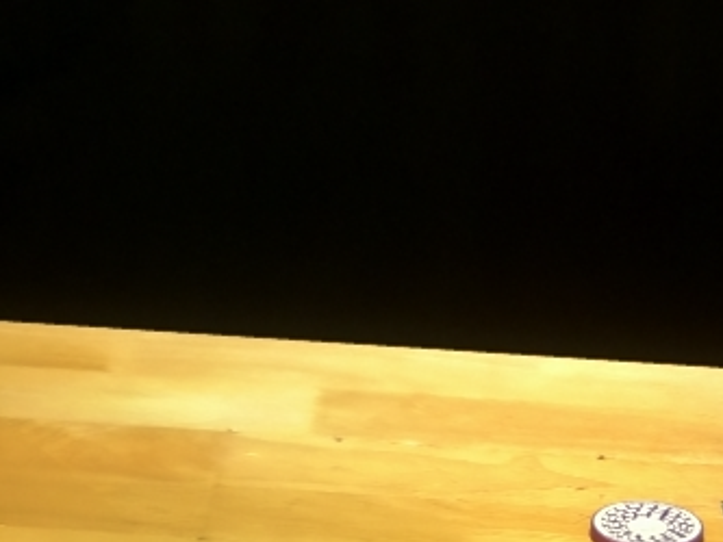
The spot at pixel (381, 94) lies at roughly 3.04 metres from the camera.
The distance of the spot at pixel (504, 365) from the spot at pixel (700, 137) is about 0.28 metres.
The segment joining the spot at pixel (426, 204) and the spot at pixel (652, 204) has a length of 0.16 metres.
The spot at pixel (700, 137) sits 3.01 metres from the camera.
